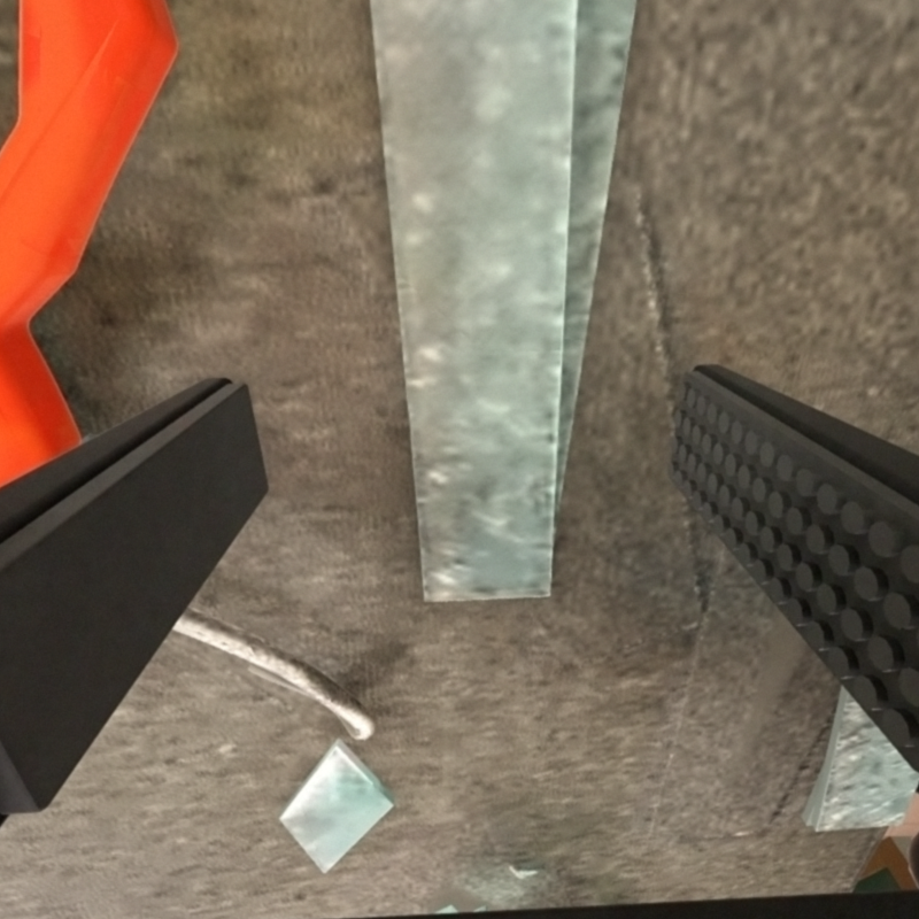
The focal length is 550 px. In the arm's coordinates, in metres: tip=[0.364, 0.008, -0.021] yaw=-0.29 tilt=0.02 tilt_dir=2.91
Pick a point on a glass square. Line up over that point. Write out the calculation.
Glass square: pixel (329, 795)
Where the gripper would land: (465, 369)
Error right in the image ≈ -0.058 m
Error up in the image ≈ -0.168 m
Image right, in the arm's axes = (cos(yaw), sin(yaw)) = (cos(-0.29), sin(-0.29)) = (0.958, -0.286)
Image up, in the arm's axes = (-sin(yaw), cos(yaw)) = (0.286, 0.958)
Move = error right * image right + error up * image up = -0.058 * (0.958, -0.286) + (-0.168) * (0.286, 0.958) = (-0.104, -0.144) m
Goal = tip + move = (0.364, 0.008) + (-0.104, -0.144) = (0.260, -0.136) m
Length of the move = sqrt((-0.104)^2 + (-0.144)^2) = 0.178 m
Lined up before moving (within 0.02 m)? 0.178 >= 0.02, so no
